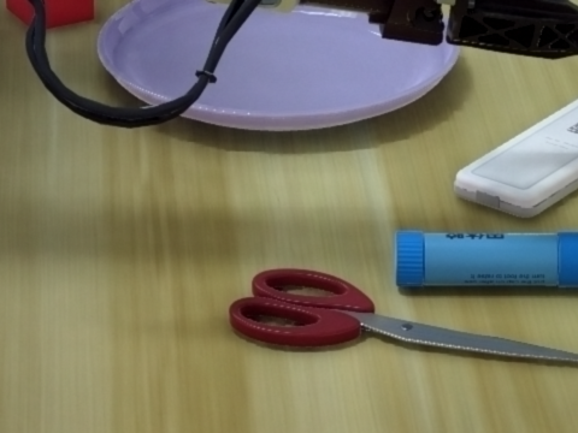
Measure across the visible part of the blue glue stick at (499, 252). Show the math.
Actual span: about 2.4 cm
Edges: (499, 233), (499, 285)
Span in the image = 285 - 233 = 52 px
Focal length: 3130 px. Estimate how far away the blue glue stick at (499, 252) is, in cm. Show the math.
Distance from the camera = focal length * actual span / span in the image = 3130 * 2.4 / 52 = 144.5 cm
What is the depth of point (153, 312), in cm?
146.1
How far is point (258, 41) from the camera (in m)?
1.74
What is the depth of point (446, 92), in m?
1.69
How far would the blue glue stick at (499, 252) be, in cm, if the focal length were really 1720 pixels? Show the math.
Distance from the camera = focal length * actual span / span in the image = 1720 * 2.4 / 52 = 79.4 cm
